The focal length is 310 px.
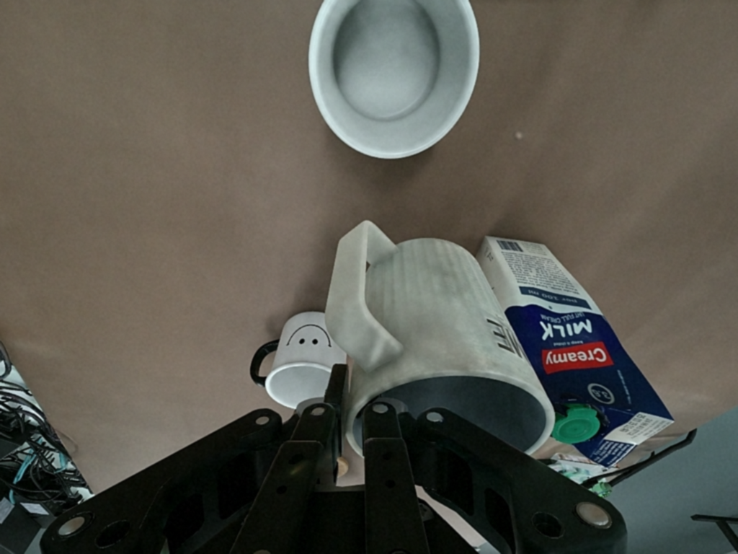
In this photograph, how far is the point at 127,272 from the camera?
14.67 inches

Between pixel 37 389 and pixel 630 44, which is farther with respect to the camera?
pixel 37 389

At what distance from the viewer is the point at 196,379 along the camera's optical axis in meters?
0.502

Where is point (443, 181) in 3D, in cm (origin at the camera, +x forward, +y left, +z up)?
(31.0, -7.4, 9.4)

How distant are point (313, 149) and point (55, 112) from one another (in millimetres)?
219

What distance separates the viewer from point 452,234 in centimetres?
34.7

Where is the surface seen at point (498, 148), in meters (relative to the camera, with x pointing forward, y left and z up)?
(0.292, -0.120, 0.119)

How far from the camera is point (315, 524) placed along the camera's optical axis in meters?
0.071

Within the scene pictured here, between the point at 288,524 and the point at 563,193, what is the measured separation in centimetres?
35.9

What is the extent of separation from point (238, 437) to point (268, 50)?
0.272 m

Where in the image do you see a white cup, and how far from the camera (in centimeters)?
(361, 52), 24.3 centimeters

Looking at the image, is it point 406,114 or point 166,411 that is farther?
point 166,411

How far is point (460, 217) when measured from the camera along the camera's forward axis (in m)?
0.334

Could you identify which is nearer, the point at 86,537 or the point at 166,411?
the point at 86,537

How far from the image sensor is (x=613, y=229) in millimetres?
345

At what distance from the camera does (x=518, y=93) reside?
10.41 inches

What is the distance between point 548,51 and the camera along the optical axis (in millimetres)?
247

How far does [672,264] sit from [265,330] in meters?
0.516

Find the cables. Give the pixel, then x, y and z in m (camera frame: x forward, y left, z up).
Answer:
(21, 469), at (0.662, 0.731, -0.405)
